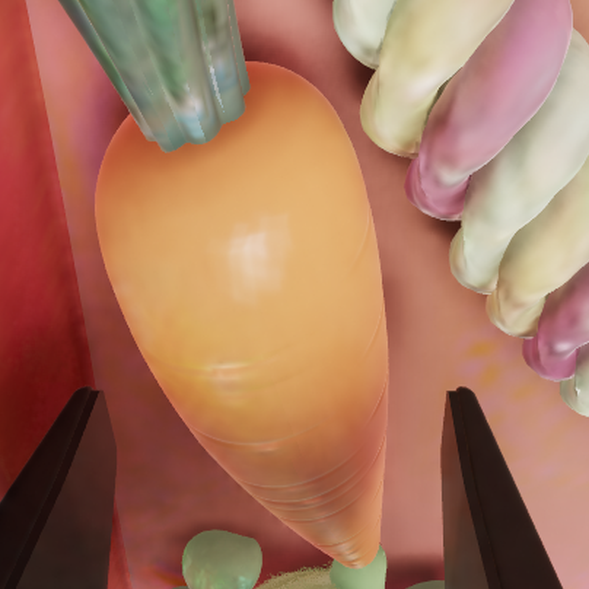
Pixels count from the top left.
Estimate the distance from the camera to point (366, 261). Use m. Roughly is fine.
0.07
What's the depth to the orange toy carrot @ (283, 245), in m? Roughly is fine.
0.06
Compute the norm of the vector from the orange toy carrot @ (283, 245) to point (366, 261). Use m. Roughly is fine.
0.01
